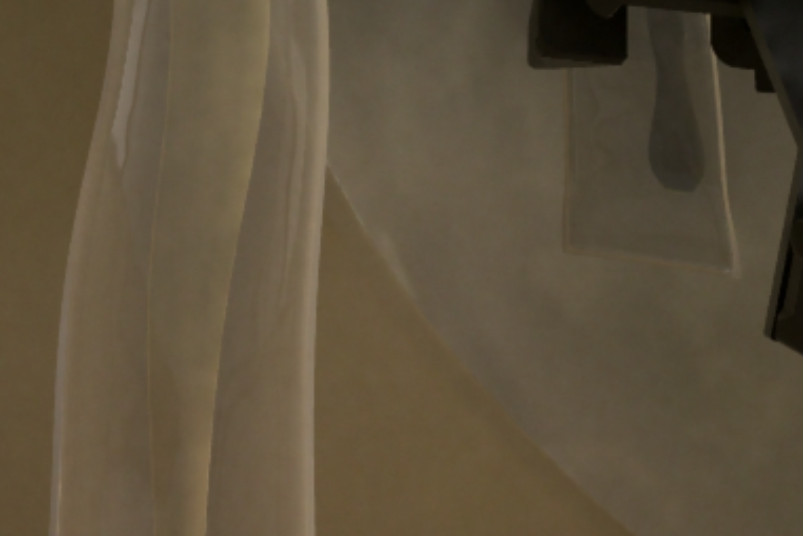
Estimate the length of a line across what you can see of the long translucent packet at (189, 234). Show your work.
True span ≈ 3.0 cm
Opposite edges: (71, 232), (320, 237)
Apparent span = √((320 − 71)² + (237 − 232)²) = 249 px
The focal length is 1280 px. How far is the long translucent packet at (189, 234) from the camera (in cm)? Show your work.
Distance = focal length × true span ÷ apparent span = 1280 × 3.0 ÷ 249 = 15.4 cm
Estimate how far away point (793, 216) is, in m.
0.25
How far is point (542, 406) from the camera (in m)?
0.29
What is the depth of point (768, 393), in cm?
31.8
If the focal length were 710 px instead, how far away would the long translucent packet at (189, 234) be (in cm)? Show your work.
Distance = focal length × true span ÷ apparent span = 710 × 3.0 ÷ 249 = 8.6 cm
